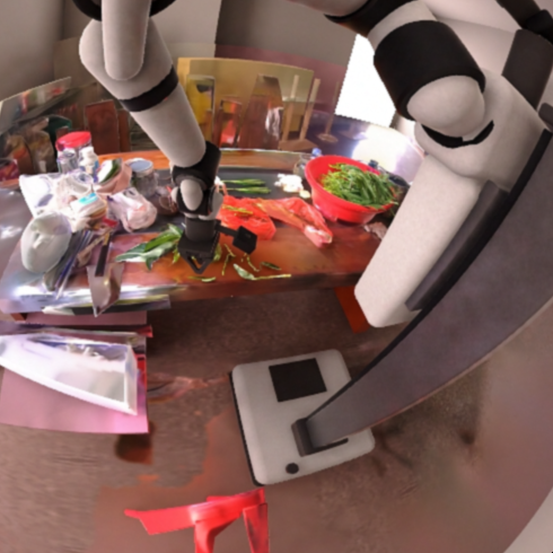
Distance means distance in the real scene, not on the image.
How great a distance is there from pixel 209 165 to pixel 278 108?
1545mm

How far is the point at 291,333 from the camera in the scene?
4.468 feet

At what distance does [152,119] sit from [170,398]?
109.5cm

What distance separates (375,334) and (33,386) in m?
1.570

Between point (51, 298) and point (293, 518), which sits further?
point (293, 518)

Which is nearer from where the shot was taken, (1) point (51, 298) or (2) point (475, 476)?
(1) point (51, 298)

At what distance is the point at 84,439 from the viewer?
0.779 m

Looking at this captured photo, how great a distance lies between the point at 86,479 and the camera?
0.671m

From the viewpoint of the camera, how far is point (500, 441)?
103.1cm

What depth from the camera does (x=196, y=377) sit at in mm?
1108

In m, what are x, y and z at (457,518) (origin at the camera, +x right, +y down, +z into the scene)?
(0.903, 1.199, 0.736)

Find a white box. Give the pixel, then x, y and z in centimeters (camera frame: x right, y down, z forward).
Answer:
[112,366], at (-38.3, 21.0, 53.0)

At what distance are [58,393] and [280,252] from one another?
29.11 inches

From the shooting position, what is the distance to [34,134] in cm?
105.6

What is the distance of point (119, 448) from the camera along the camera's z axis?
2.648 ft

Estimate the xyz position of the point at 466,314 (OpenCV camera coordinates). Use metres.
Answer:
(0.235, 0.047, 0.276)

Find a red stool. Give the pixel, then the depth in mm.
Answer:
[172, 518], 446 mm

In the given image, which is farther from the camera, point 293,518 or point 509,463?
point 509,463

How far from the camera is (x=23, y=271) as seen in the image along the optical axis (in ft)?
1.586
